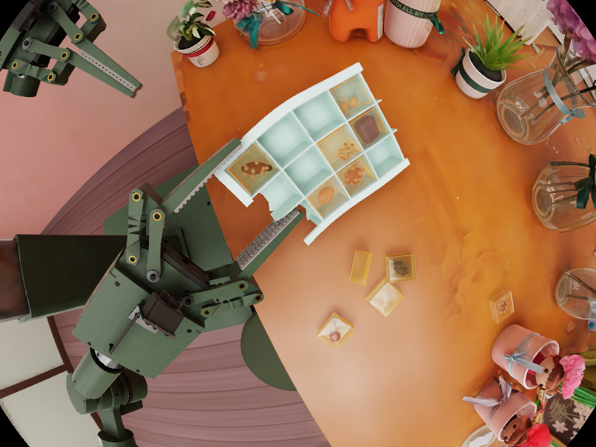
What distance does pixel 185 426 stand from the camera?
105.6 centimetres

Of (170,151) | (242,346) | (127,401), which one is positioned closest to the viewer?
(127,401)

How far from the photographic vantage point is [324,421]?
0.796ft

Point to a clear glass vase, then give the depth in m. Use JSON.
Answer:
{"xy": [566, 211], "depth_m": 0.147}

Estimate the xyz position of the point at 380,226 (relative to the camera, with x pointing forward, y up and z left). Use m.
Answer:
(0.245, -0.004, -0.087)

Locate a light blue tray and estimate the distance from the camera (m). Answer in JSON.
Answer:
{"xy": [304, 170], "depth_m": 0.211}

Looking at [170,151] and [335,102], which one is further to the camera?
[170,151]

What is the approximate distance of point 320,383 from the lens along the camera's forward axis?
0.246 meters

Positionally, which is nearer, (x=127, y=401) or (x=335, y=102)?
(x=335, y=102)

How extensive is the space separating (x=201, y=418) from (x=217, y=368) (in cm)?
47.8

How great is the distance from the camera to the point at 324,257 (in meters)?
0.252

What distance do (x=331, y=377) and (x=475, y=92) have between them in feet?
1.302

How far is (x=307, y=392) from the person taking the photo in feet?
0.814

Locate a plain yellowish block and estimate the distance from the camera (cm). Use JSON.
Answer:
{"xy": [357, 277], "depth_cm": 22.0}

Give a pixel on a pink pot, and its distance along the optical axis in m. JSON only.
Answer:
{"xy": [531, 358], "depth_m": 0.139}

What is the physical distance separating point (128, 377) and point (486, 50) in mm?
617

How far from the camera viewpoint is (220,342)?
1032 mm

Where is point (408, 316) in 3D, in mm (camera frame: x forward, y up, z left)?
(236, -104, -124)

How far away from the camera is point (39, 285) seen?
22.4 centimetres

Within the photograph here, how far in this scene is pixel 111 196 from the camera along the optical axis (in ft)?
3.840

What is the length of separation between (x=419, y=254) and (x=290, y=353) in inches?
7.24
